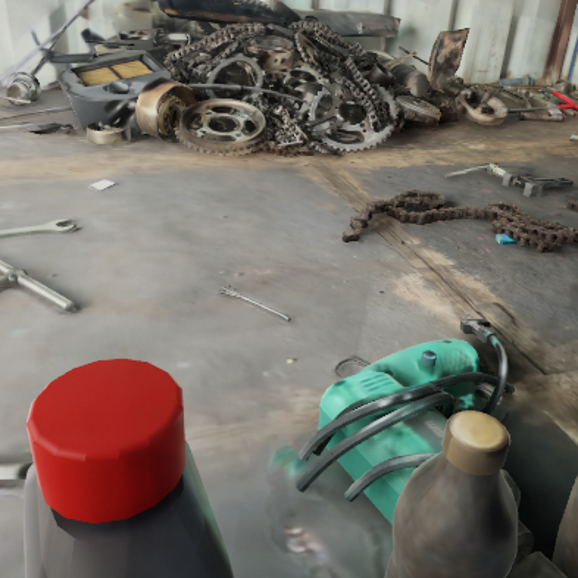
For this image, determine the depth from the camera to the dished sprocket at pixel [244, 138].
105.7 centimeters
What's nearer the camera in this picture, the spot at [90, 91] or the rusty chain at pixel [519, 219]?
the rusty chain at pixel [519, 219]
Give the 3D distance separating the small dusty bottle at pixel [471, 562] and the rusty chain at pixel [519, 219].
63.9 centimeters
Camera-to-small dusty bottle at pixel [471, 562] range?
27.4 centimeters
